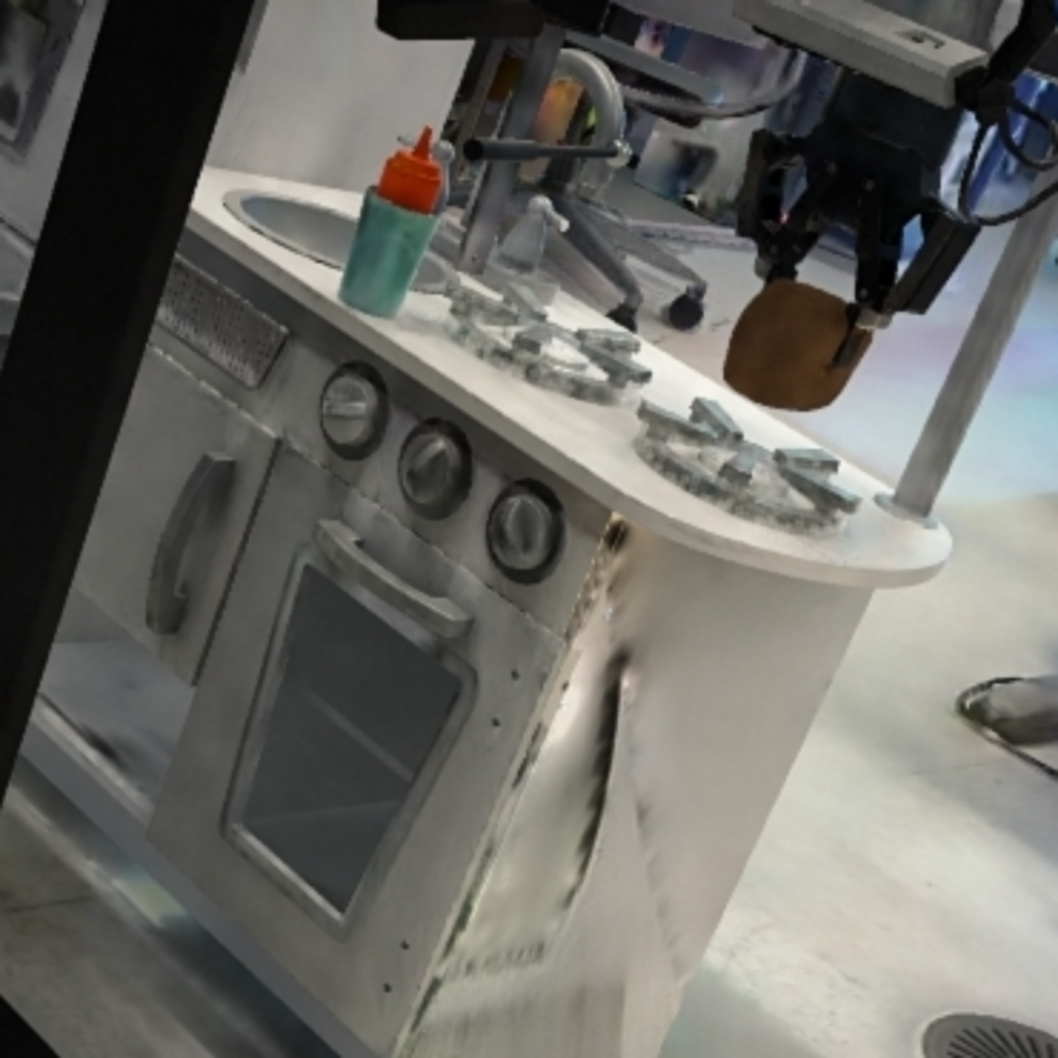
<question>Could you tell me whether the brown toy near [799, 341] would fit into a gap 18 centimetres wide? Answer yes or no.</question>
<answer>Yes.</answer>
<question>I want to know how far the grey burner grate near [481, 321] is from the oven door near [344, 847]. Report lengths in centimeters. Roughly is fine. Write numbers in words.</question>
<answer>Thirty-four centimetres.</answer>
